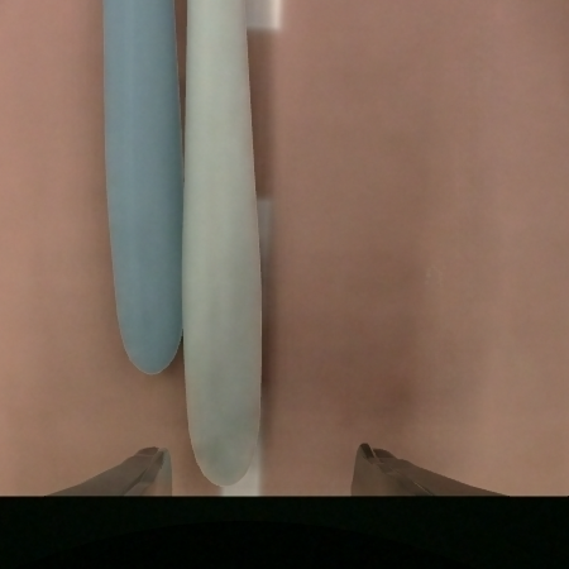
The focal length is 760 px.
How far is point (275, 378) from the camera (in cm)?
15.2
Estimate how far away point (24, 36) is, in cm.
14.0
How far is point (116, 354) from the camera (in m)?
0.151
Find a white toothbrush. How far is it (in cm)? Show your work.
Position in the image: (221, 450)
Edges: (183, 206), (256, 206)
Size in pixels = 256 - 183 = 73 px
Actual size ≈ 1.3 cm
Distance = focal length · actual size / size in pixels = 760 · 1.3 / 73 = 13.5 cm
